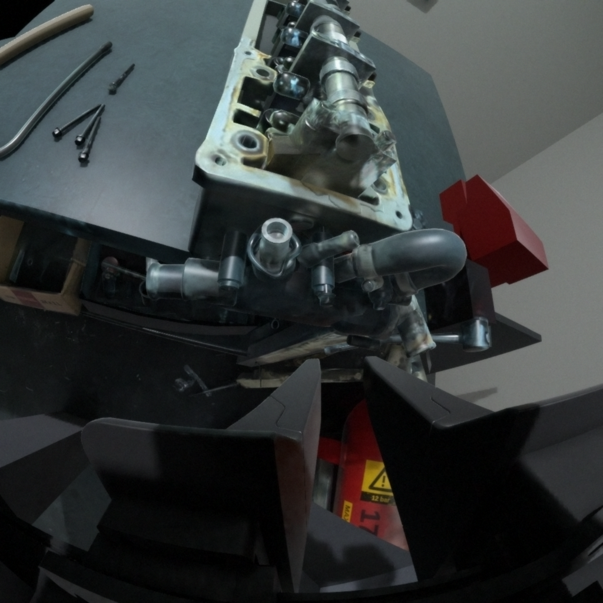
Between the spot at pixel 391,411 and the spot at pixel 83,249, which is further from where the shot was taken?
The spot at pixel 83,249, it's more distant.
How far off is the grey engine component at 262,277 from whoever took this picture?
Roughly 0.175m.
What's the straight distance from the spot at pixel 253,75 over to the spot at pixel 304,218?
It comes to 0.115m.
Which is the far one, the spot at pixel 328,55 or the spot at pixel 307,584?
The more distant is the spot at pixel 307,584.
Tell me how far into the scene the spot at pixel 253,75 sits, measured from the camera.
About 0.174m.
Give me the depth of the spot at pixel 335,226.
That's 0.193m.
